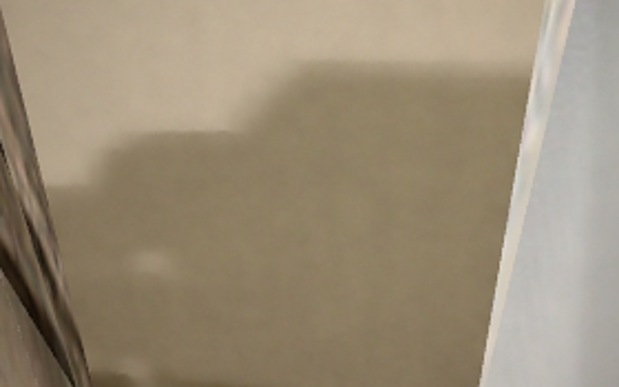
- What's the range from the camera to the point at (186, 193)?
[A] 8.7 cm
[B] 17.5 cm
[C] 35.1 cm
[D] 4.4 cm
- A
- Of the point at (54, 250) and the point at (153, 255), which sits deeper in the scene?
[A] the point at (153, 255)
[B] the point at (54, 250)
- B
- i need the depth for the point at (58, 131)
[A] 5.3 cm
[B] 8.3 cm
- B
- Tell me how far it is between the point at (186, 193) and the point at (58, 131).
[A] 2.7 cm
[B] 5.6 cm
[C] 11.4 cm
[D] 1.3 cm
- D
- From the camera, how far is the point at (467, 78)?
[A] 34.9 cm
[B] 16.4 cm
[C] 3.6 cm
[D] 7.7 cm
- D
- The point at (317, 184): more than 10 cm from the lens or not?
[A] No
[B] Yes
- A
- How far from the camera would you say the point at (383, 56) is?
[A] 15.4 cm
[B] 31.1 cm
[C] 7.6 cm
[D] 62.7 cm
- C
